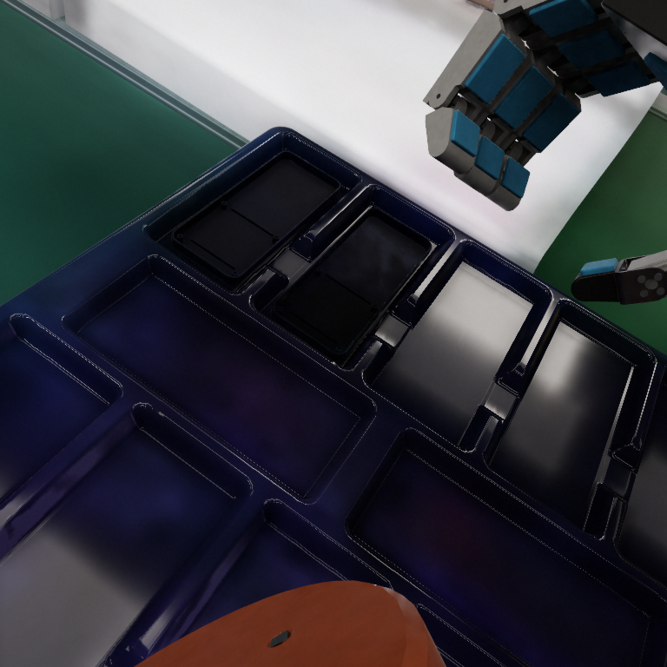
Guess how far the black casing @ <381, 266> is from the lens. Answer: Its depth is about 15.5 inches.
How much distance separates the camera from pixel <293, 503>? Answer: Estimated at 10.8 inches.
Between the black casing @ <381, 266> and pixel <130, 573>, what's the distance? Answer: Around 9.3 inches.
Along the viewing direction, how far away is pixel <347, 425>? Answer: I'd say 12.6 inches.
